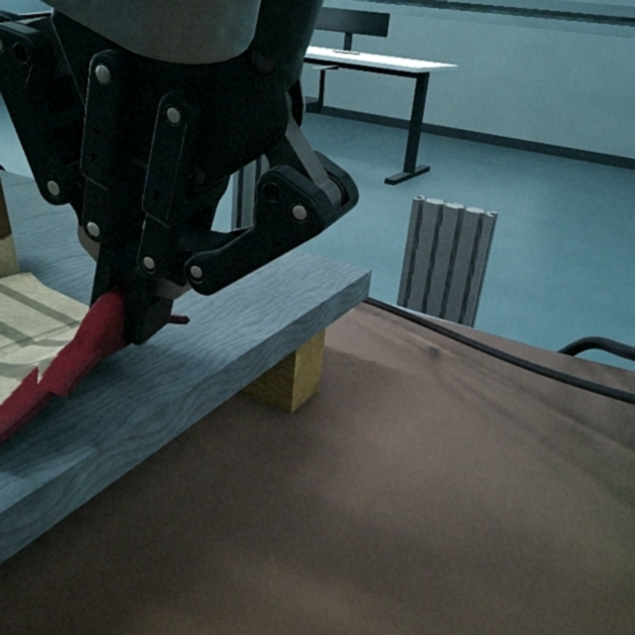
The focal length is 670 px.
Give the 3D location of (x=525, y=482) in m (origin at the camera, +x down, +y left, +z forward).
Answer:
(0.099, -0.125, 0.404)

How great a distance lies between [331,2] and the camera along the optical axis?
3.707 ft

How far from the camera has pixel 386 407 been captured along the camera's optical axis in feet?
1.53

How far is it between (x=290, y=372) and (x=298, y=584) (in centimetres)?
15.0

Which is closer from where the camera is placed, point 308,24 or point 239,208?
point 308,24

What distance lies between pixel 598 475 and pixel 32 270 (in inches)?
14.41

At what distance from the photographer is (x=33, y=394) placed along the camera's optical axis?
0.24m

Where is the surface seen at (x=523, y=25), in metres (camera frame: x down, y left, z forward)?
(-0.433, -0.305, 0.996)

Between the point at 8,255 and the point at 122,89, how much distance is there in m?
0.20

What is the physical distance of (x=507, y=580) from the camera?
0.33m

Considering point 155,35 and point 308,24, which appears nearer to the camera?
point 155,35

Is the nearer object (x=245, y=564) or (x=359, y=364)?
(x=245, y=564)

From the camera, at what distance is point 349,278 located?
17.02 inches

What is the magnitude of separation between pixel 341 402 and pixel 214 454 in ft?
0.35

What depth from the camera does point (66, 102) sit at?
0.783ft

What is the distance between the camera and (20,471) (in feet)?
0.77

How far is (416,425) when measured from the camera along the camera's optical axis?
0.45 metres

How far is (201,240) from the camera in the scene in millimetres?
230

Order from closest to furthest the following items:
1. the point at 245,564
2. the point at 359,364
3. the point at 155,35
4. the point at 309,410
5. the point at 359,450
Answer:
the point at 155,35 < the point at 245,564 < the point at 359,450 < the point at 309,410 < the point at 359,364

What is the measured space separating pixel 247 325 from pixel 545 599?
19.9cm

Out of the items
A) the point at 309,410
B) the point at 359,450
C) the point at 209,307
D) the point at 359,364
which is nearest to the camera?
the point at 209,307

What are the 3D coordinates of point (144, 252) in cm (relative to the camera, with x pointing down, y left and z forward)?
(-2.2, 5.8, 22.7)

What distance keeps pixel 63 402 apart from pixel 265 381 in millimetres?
188
